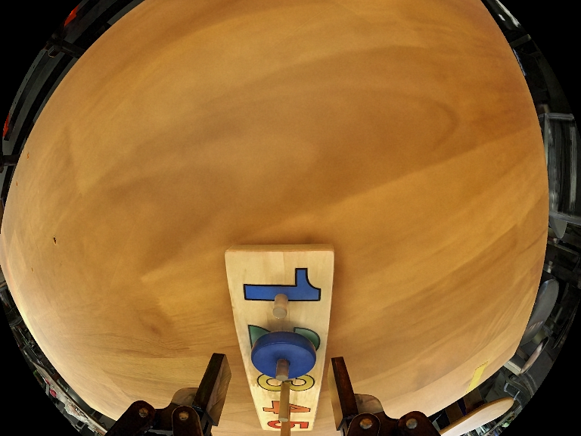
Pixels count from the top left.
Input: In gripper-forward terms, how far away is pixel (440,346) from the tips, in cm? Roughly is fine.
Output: ~2 cm
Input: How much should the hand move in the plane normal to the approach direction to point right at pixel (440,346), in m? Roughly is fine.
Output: Right 0.14 m, down 0.04 m
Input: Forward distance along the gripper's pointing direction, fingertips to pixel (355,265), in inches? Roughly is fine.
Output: ~1 in
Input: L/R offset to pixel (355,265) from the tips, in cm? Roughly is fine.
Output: Right 4 cm
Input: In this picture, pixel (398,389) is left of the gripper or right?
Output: Right
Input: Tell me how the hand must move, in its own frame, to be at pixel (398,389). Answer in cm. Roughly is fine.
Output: Right 12 cm, down 10 cm, forward 2 cm
